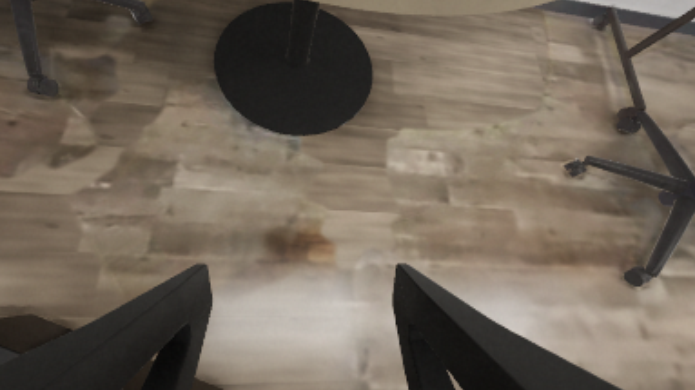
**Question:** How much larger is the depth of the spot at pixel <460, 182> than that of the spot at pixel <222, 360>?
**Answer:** The spot at pixel <460, 182> is more remote from the camera than the spot at pixel <222, 360> by 33.4cm.

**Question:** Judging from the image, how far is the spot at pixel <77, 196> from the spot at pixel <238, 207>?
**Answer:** The 3D distance between the spot at pixel <77, 196> and the spot at pixel <238, 207> comes to 43.7cm.

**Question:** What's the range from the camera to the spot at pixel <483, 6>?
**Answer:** The z-distance from the camera to the spot at pixel <483, 6> is 31.0cm.

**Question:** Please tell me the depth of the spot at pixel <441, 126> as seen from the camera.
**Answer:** Measured from the camera, the spot at pixel <441, 126> is 116.4cm away.

